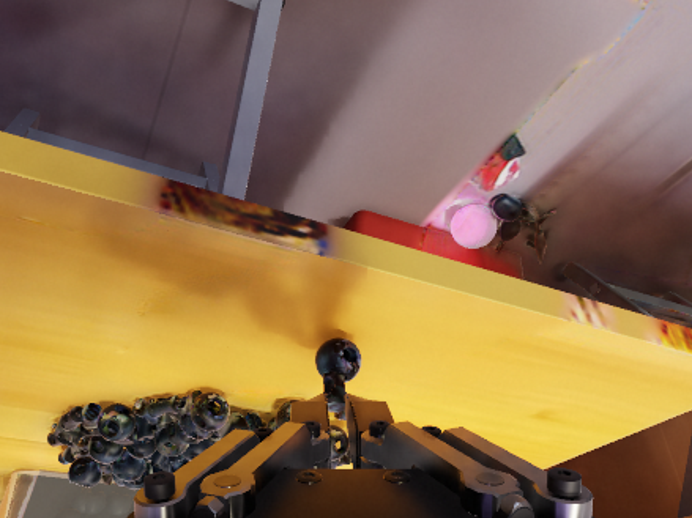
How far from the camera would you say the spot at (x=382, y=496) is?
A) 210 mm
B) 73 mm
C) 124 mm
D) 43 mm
C
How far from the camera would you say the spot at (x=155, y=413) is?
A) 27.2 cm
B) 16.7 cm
A
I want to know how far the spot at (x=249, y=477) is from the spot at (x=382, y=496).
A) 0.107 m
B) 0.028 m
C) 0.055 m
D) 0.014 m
B
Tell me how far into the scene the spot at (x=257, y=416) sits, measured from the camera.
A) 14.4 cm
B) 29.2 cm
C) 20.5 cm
B
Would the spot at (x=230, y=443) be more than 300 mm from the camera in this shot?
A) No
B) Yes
A
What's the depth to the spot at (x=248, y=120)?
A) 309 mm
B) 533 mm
B
